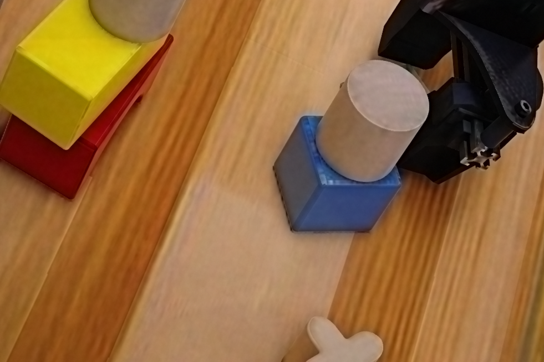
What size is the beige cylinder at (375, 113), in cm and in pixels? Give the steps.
Physical size ≈ 4.1 cm
Edge pixels: (337, 172), (405, 69)
Size in the image = √((405 - 337)² + (172 - 69)²) = 123 px
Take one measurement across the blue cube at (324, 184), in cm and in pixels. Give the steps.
Physical size ≈ 4.1 cm
Edge pixels: (279, 154), (378, 220)
Size in the image = √((378 - 279)² + (220 - 154)²) = 119 px
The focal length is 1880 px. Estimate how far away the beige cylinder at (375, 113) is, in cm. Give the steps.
Depth = focal length · physical size / size in the image = 1880 · 4.1 / 123 = 62.7 cm
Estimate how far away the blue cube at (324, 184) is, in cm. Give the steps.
Depth = focal length · physical size / size in the image = 1880 · 4.1 / 119 = 64.8 cm
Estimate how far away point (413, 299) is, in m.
0.640
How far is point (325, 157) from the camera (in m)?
0.623
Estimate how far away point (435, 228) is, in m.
0.663
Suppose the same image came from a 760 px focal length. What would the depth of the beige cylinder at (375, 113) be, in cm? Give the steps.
Depth = focal length · physical size / size in the image = 760 · 4.1 / 123 = 25.3 cm
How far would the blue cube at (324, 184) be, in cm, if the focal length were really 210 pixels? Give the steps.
Depth = focal length · physical size / size in the image = 210 · 4.1 / 119 = 7.2 cm
